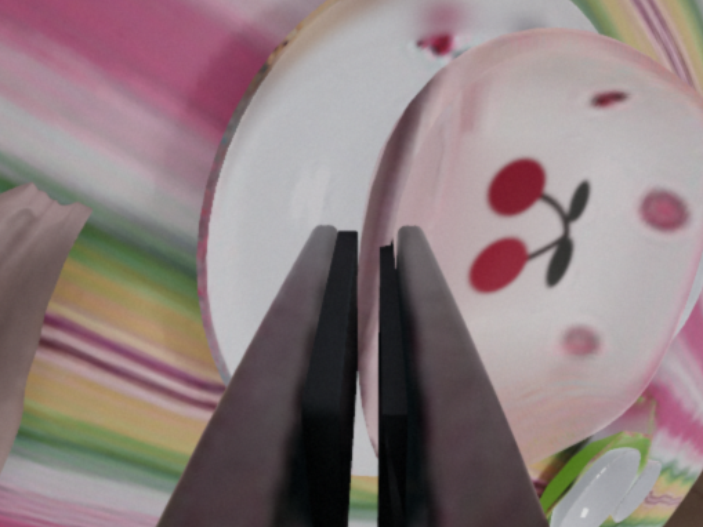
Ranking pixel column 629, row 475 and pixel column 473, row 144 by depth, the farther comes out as pixel column 629, row 475.
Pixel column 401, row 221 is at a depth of 4 inches.
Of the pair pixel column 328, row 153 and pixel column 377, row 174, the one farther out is pixel column 328, row 153.
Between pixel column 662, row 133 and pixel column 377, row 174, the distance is 4 inches.
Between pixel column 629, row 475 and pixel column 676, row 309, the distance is 8 inches.
